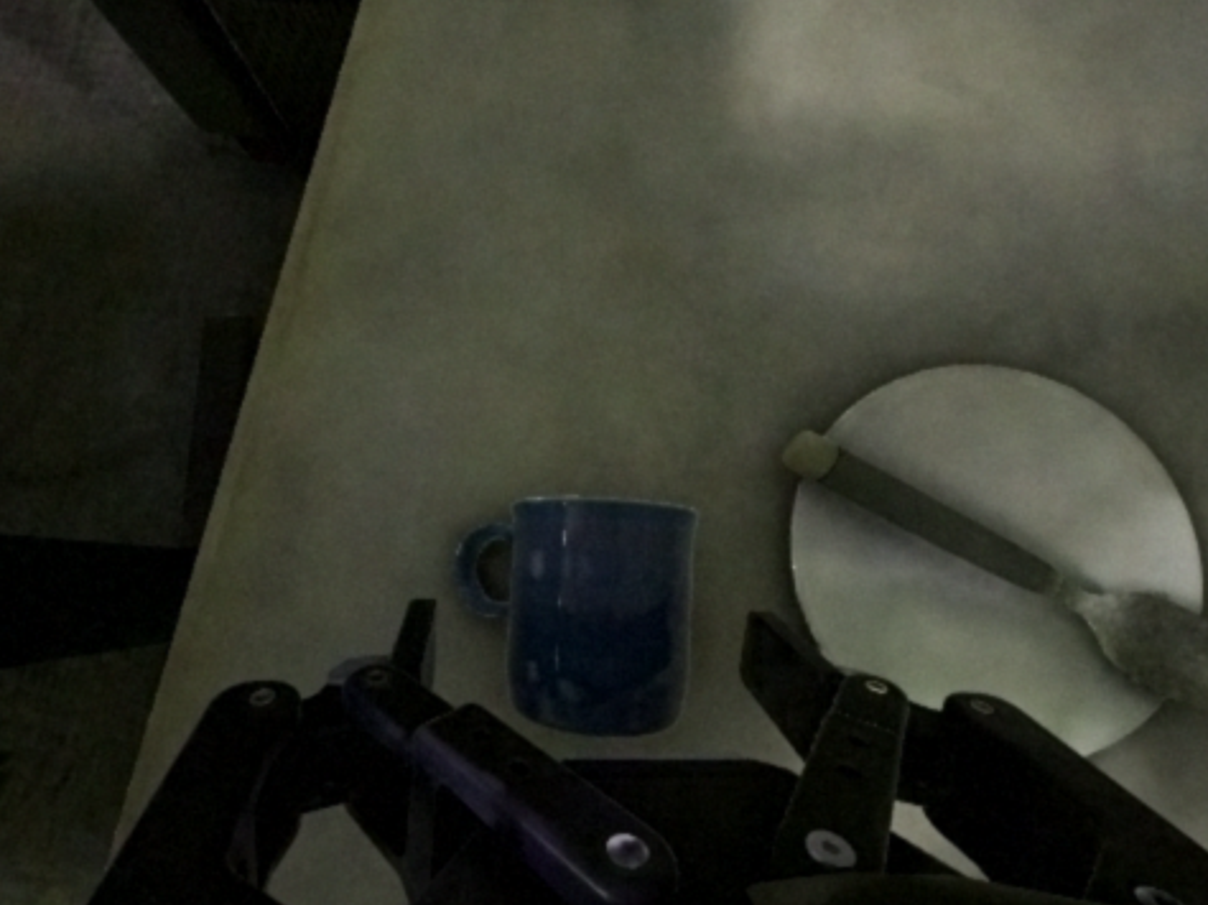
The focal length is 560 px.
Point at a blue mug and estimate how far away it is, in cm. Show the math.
Location: (577, 651)
Edge pixels: (566, 731), (578, 497)
Span in pixels = sqrt((578 - 566)^2 + (731 - 497)^2) = 234 px
Physical span: about 6.5 cm
Distance from the camera = focal length * physical span / span in pixels = 560 * 6.5 / 234 = 15.6 cm
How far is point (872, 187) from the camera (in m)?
0.239
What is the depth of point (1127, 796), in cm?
8.8
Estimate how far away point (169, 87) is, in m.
0.624
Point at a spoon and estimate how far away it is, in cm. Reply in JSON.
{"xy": [1181, 636], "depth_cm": 19.0}
